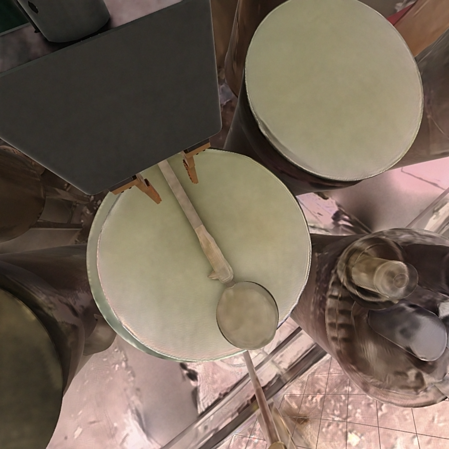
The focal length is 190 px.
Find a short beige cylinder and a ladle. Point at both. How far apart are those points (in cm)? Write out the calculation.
Short beige cylinder: pixel (371, 271), depth ≈ 34.8 cm
Ladle: pixel (248, 318), depth ≈ 28.2 cm
Offset in the image plane ≈ 24.2 cm
Depth offset = 34.8 − 28.2 = 6.6 cm
Straight-line distance = √(offset in the image plane² + depth offset²) = √(24.2² + 6.6²) = 25.1 cm
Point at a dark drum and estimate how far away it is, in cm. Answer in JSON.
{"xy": [29, 205], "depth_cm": 67.0}
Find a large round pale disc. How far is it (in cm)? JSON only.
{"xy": [93, 266], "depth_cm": 31.6}
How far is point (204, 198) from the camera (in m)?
0.33
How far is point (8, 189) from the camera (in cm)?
59.1
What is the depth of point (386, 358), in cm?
39.7
